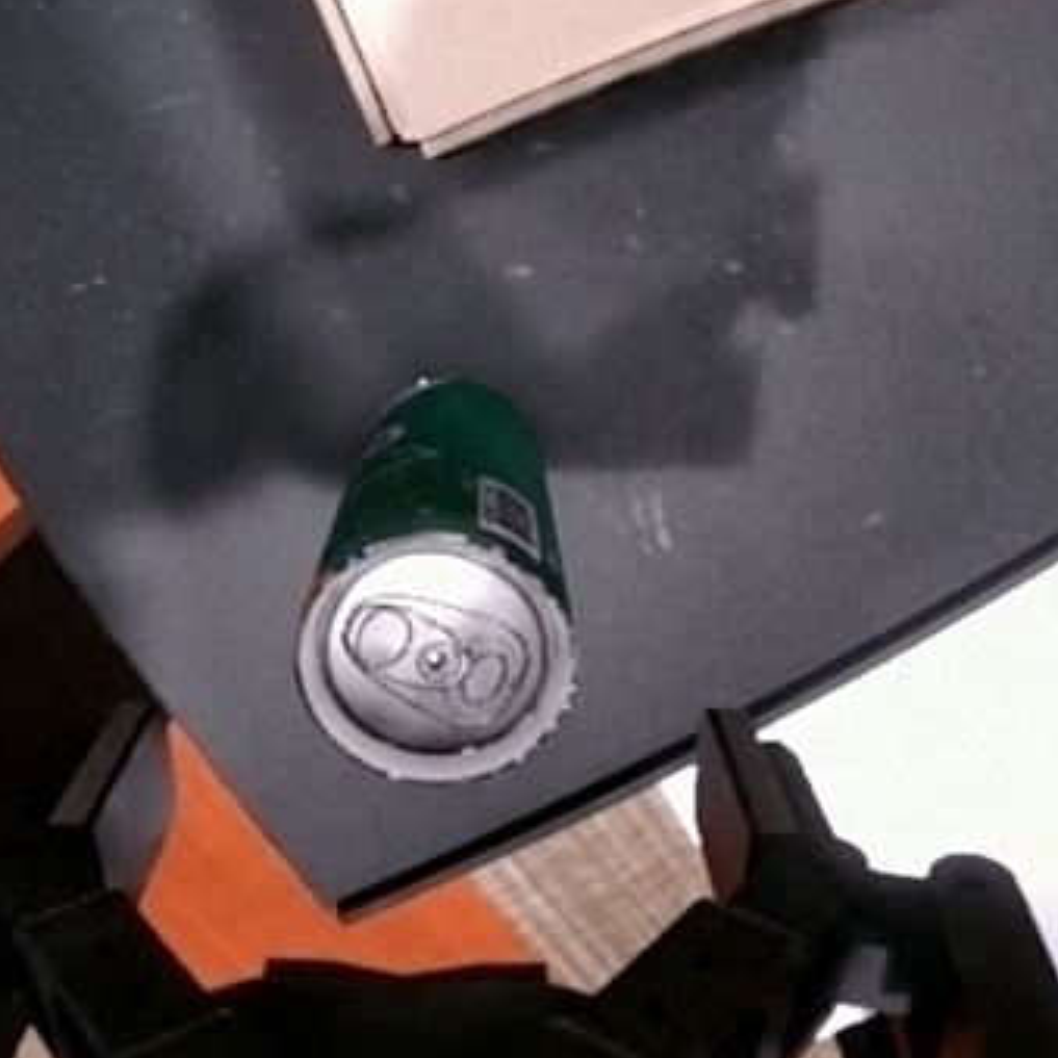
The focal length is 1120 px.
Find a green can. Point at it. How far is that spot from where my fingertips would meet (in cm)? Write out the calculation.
Where the fingertips would meet: at (432, 742), depth ≈ 18.0 cm
Green can: at (444, 494), depth ≈ 21.4 cm
Ahead = object depth − fingertip depth = 21.4 − 18.0 = 3.4 cm
Right of the fingertips ≈ 0.1 cm
Down from the fingertips ≈ -4.0 cm
Total distance = √(ahead² + right² + down²) = √(3.4² + 0.1² + (-4.0)²) = 5.3 cm
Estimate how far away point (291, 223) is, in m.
0.306
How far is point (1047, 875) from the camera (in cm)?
38.4
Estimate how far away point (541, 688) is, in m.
0.208
